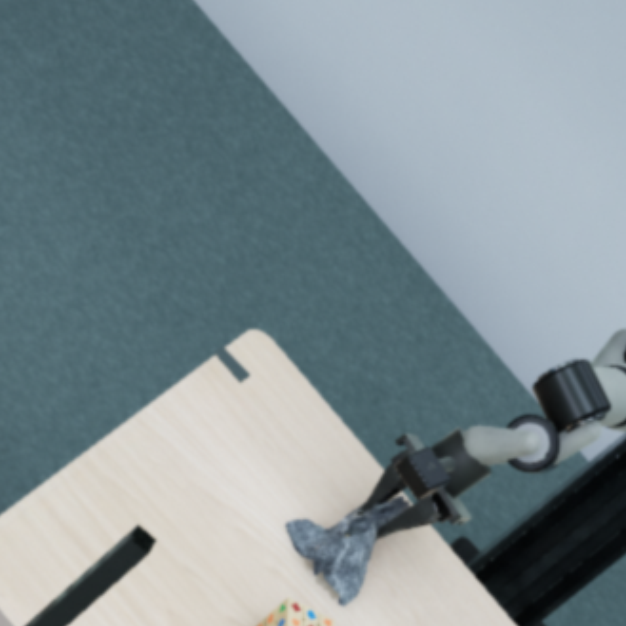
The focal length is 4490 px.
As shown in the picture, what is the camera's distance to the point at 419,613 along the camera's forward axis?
4.539 m

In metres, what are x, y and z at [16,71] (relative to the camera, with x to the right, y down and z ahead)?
(-0.382, -0.311, 5.783)

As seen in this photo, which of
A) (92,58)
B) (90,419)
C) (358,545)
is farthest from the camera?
(92,58)

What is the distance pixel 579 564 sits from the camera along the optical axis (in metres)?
5.146

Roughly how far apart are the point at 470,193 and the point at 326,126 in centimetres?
25.5

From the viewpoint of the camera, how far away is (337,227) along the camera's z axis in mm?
6030

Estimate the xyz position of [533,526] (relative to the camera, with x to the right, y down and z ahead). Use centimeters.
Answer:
(25.2, 24.4, 514.0)

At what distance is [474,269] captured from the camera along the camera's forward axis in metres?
6.177

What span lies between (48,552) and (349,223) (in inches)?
73.55

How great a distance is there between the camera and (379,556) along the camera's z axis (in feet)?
14.929

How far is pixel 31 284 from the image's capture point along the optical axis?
18.236 ft

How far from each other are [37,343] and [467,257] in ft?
2.894

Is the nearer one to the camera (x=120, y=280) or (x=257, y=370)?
(x=257, y=370)

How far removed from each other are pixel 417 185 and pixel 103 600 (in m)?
2.035

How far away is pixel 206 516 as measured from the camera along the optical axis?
173.83 inches

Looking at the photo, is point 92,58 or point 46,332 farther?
point 92,58

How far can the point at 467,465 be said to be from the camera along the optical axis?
4483mm
